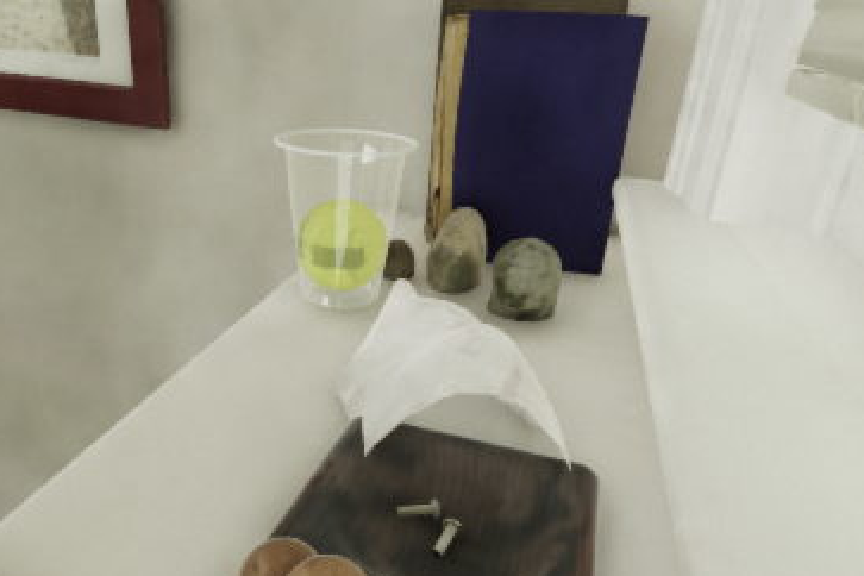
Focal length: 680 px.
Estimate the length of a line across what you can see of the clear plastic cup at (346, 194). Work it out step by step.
Actual span ~ 13.3 cm
Endpoints: (346, 128), (346, 308)
Apparent span = 308 - 128 = 180 px
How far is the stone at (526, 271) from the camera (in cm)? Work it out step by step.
Actual span ~ 5.7 cm
Endpoints: (519, 320), (532, 238)
Apparent span = sqrt((532 - 519)**2 + (320 - 238)**2) = 83 px
Depth = focal length * actual span / apparent span = 680 * 5.7 / 83 = 46.7 cm
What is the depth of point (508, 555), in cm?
25.2
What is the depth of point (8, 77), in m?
0.776
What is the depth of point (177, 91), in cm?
74.4
